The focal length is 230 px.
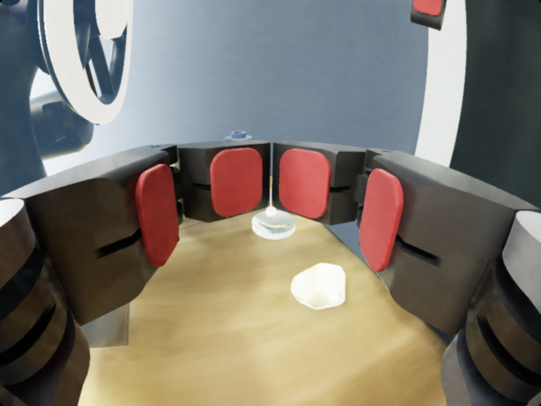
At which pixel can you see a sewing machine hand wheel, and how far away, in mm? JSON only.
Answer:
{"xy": [74, 34], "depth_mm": 43}

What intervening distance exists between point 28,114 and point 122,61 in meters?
0.080

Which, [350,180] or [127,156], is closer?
[127,156]

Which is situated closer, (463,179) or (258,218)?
(463,179)

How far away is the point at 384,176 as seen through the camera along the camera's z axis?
0.227ft

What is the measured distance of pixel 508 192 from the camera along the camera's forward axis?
11.38 inches

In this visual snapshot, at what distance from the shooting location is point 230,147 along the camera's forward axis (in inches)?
4.34

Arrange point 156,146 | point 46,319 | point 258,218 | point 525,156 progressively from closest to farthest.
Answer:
point 46,319, point 156,146, point 258,218, point 525,156

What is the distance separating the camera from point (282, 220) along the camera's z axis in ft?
0.484

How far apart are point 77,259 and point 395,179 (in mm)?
94

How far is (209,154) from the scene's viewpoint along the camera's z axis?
0.104 meters

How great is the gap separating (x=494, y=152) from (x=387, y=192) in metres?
0.495

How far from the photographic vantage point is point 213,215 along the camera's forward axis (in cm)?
11.5

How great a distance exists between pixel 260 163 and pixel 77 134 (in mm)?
155

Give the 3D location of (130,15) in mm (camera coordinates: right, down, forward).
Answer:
(-111, -150, 117)

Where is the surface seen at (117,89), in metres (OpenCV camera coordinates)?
(-0.103, -0.076, 0.120)

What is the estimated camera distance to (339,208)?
0.114m

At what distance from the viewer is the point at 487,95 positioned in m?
0.289
